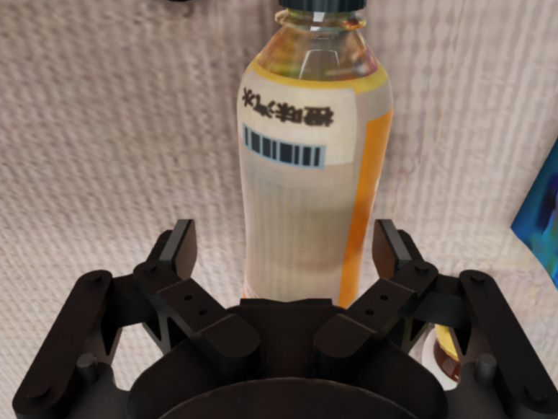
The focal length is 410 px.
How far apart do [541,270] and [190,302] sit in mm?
236

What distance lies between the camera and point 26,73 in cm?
19.3

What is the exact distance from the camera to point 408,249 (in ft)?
0.570

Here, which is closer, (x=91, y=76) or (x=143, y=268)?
(x=143, y=268)

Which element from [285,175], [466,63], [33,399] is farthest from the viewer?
[466,63]

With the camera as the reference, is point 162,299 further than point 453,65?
No

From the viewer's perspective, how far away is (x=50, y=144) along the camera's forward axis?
21.7 cm

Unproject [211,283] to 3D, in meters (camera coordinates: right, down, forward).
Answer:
(-0.045, 0.049, 0.279)

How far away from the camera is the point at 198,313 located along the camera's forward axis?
124mm

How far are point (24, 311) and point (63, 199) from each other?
0.119 metres

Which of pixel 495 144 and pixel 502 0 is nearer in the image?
pixel 502 0

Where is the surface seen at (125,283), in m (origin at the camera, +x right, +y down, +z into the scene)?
(-0.057, 0.027, 0.154)

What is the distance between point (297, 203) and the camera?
15.8 cm

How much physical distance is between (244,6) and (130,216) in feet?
0.453

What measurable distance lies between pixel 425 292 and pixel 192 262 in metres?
0.103

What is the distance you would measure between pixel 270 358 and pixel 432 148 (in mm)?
145

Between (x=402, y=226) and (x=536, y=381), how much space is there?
0.140 m

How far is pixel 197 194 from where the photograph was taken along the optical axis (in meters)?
0.234

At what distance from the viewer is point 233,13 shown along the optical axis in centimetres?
17.4

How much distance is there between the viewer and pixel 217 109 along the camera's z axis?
20.2cm

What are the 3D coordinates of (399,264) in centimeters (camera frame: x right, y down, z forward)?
(4.7, 2.1, 16.1)

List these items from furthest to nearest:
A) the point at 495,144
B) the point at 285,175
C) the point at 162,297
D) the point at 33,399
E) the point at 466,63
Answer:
the point at 495,144 → the point at 466,63 → the point at 285,175 → the point at 162,297 → the point at 33,399

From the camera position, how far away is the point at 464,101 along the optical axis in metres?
0.195
